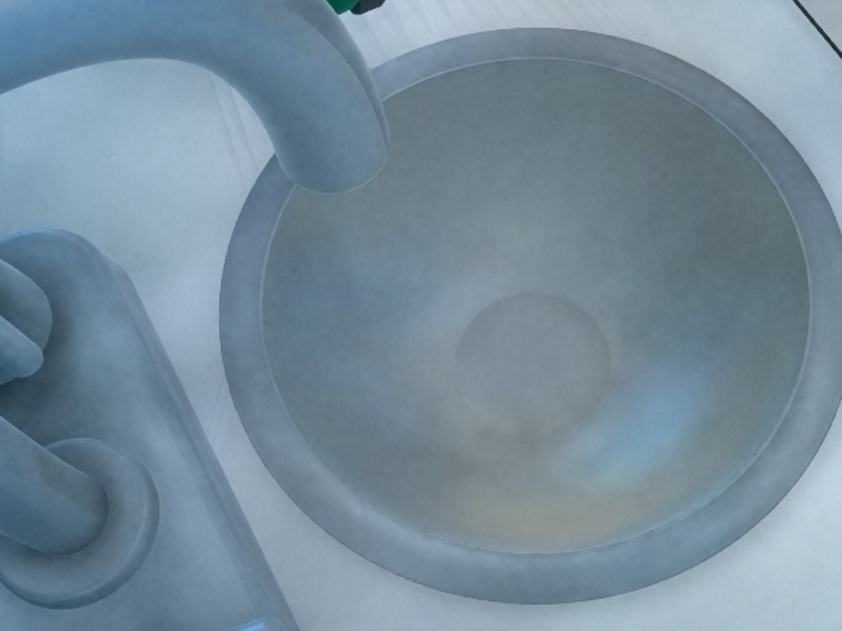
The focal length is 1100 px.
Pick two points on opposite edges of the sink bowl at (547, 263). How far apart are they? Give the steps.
Actual size ≈ 16.0 cm
Edges: (310, 516), (769, 119)
Apparent size = √((769 - 310)² + (516 - 119)²) = 607 px
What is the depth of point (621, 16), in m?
0.316
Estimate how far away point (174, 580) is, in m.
0.240
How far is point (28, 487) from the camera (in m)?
0.206
